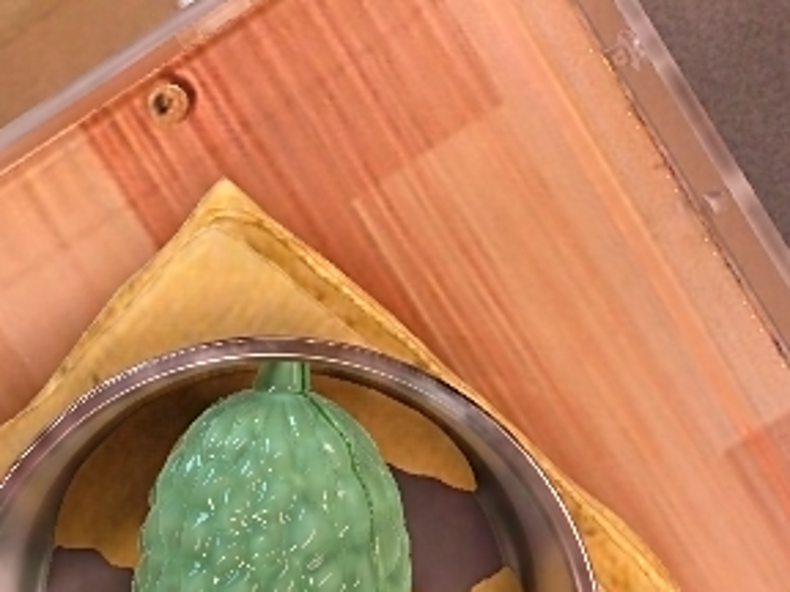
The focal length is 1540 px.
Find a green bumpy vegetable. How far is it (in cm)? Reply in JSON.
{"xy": [325, 557], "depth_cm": 21.3}
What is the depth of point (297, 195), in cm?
25.0
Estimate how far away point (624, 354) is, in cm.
25.3
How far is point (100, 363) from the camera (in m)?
0.248
